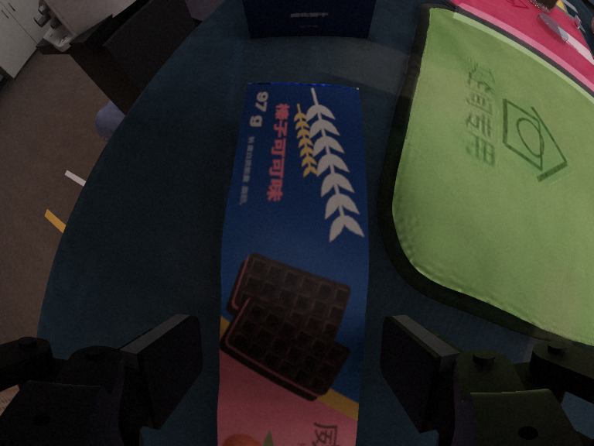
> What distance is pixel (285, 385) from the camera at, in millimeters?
83 millimeters.
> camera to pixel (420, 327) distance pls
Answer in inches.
2.7 inches.
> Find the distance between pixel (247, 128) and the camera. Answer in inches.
4.3 inches.
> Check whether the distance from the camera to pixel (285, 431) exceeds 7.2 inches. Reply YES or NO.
NO.
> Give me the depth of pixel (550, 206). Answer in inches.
5.3 inches.
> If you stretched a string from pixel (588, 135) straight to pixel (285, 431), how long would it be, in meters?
0.344 meters.
